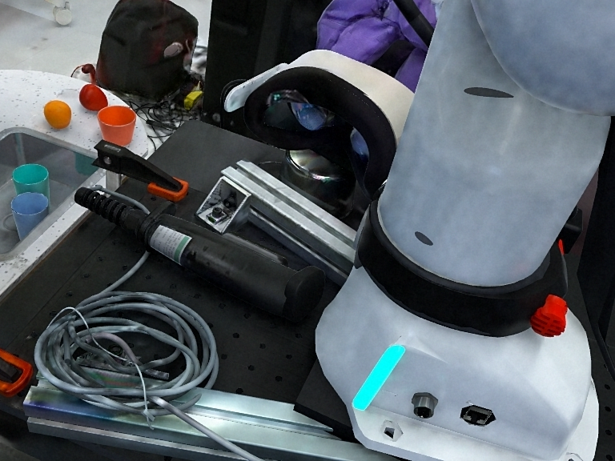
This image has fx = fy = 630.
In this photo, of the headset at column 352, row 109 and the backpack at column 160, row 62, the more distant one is the backpack.
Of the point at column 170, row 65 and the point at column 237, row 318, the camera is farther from the point at column 170, row 65.
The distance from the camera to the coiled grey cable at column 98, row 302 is 51.7 cm.
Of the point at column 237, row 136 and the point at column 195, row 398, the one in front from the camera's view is the point at column 195, row 398.
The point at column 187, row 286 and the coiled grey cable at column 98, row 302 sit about 9.5 cm from each other.
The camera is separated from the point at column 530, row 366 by 41.4 cm.
